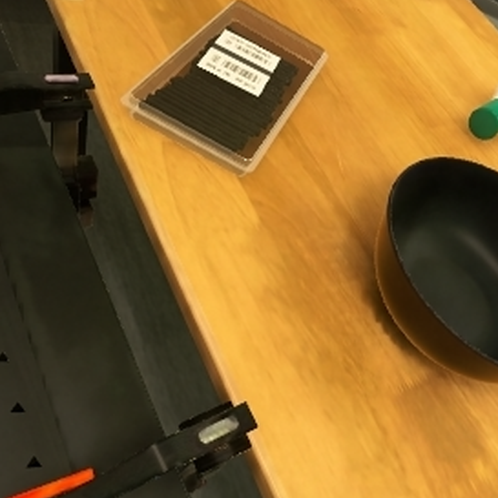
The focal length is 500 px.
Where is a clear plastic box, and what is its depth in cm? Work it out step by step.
Position in the image: (219, 64)
Endpoints: (175, 49), (286, 120)
Size in the image = sqrt((286 - 175)^2 + (120 - 49)^2) = 132 px
Actual size ≈ 10.0 cm
Distance = focal length * actual size / size in the image = 500 * 10.0 / 132 = 37.9 cm
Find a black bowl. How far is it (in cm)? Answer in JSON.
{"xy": [497, 249], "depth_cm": 40.7}
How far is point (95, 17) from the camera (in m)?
0.406
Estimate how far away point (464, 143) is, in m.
0.522
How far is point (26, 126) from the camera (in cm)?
32.4
